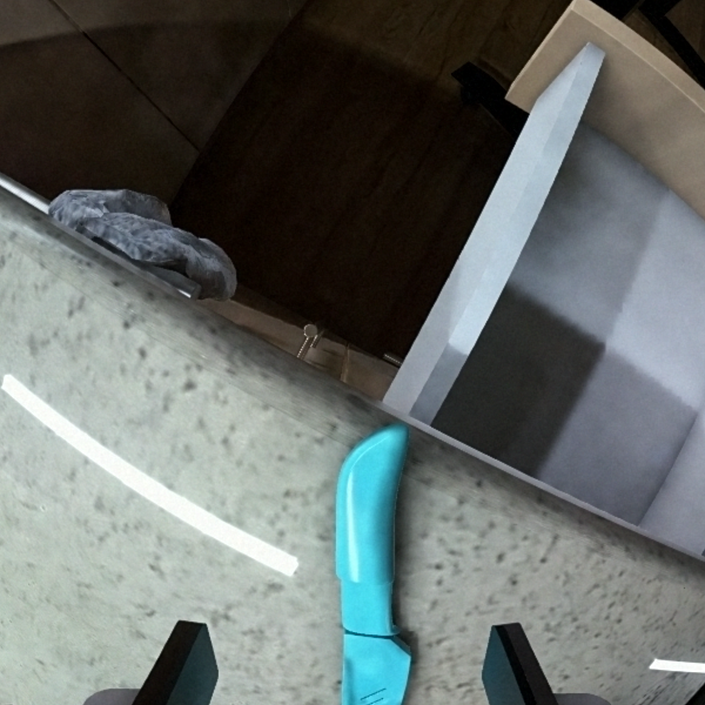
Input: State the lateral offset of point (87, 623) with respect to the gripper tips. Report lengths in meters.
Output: left: 0.131 meters
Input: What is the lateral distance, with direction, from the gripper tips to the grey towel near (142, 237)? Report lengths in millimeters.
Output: left: 115 millimeters
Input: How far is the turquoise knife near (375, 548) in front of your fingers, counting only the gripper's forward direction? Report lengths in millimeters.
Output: roughly 42 millimeters
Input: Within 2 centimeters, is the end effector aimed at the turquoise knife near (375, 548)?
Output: yes
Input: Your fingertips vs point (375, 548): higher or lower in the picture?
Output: lower
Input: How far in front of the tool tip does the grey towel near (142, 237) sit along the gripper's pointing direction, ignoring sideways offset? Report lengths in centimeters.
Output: roughly 12.7 centimeters
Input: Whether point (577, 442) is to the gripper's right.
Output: yes
